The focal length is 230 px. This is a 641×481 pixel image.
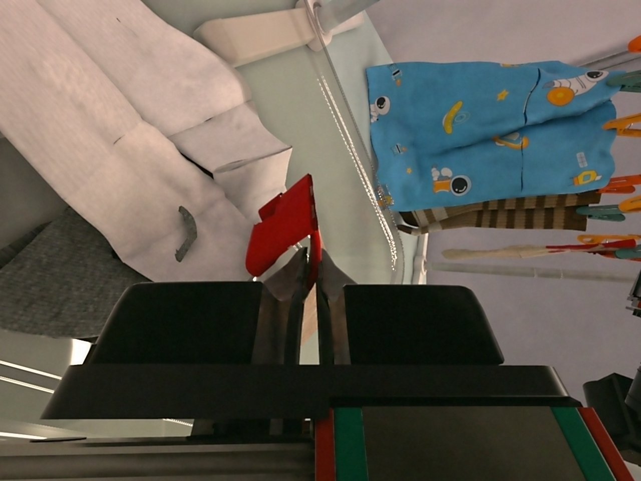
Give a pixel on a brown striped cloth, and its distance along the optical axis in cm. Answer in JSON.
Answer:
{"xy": [561, 221], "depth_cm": 39.0}

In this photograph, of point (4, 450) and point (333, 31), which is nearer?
point (4, 450)

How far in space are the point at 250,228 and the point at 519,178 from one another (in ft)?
1.379

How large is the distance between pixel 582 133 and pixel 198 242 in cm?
51.4

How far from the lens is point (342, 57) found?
1.236 feet

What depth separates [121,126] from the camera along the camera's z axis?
11.5 cm

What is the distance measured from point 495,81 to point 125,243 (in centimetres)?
51.0

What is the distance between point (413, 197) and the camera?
0.451 meters

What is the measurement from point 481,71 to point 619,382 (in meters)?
0.483

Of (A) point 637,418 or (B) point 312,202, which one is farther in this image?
(A) point 637,418

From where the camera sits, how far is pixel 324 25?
11.15 inches

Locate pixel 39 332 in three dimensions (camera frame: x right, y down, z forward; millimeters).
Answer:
(-109, 36, 90)

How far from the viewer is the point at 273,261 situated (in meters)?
0.118

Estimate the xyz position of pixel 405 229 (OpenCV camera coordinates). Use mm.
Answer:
(188, -24, 513)

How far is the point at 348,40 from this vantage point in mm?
393

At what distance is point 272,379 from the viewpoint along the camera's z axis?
0.026 meters

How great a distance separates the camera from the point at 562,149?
0.340m

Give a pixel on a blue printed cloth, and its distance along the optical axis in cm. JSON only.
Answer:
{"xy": [432, 163], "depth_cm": 43.6}
